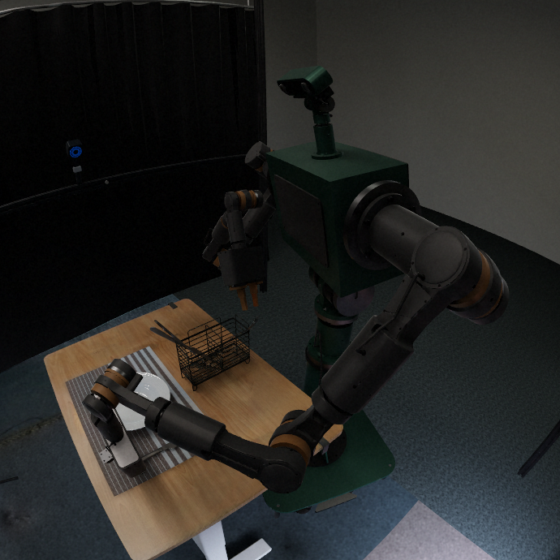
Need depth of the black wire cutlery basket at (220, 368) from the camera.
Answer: 0.96 m
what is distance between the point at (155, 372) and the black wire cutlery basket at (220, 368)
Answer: 0.20 m
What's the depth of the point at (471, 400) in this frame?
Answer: 1.69 m
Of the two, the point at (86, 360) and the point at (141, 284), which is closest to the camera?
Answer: The point at (86, 360)
